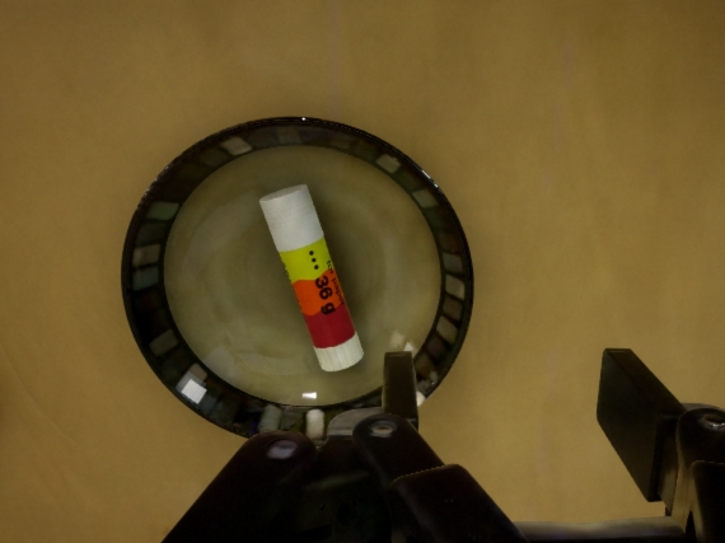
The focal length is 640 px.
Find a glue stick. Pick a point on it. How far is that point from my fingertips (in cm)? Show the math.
Where the fingertips would meet: pixel (502, 378), depth ≈ 17.3 cm
Glue stick: pixel (326, 286), depth ≈ 38.3 cm
Ahead = object depth − fingertip depth = 38.3 − 17.3 = 21.0 cm
Right of the fingertips ≈ -7.4 cm
Down from the fingertips ≈ -3.0 cm
Straight-line distance = √(ahead² + right² + down²) = √(21.0² + (-7.4)² + (-3.0)²) = 22.5 cm
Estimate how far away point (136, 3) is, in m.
0.362
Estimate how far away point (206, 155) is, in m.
0.341
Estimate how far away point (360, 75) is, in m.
0.382
